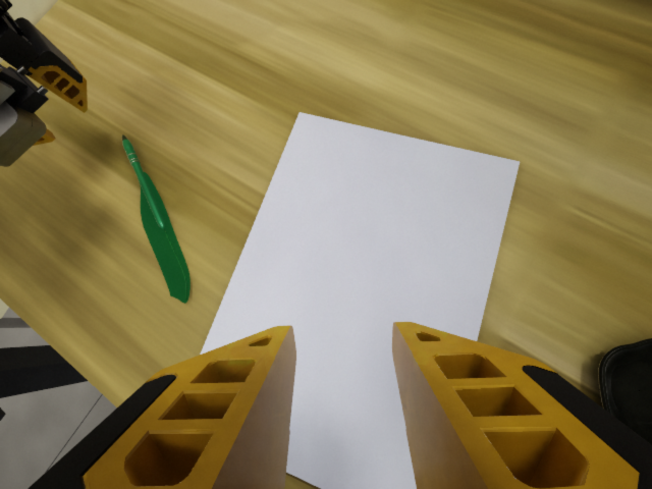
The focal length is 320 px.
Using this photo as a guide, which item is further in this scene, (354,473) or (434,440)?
(354,473)

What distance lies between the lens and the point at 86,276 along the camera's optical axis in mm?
313

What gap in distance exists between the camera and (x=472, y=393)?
0.196ft

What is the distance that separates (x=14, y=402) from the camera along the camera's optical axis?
1058 millimetres

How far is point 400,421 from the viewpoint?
0.246 metres

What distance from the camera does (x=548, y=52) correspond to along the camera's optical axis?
310 millimetres

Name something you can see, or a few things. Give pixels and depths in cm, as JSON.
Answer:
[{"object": "green feather quill pen", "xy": [158, 213], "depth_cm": 31.1}]

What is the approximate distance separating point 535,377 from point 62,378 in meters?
0.601

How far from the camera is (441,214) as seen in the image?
281 millimetres

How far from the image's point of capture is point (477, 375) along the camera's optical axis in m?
0.073

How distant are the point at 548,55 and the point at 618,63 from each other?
6.1 centimetres

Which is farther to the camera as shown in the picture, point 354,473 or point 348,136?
point 348,136

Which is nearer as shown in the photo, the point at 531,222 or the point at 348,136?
the point at 531,222

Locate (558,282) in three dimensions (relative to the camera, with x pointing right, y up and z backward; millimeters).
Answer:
(188, -31, -258)

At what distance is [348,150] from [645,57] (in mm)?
287

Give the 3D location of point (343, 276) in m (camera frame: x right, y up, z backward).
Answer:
(0.016, -0.028, -0.278)

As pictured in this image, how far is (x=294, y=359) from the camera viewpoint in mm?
99

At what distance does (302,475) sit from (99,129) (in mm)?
399
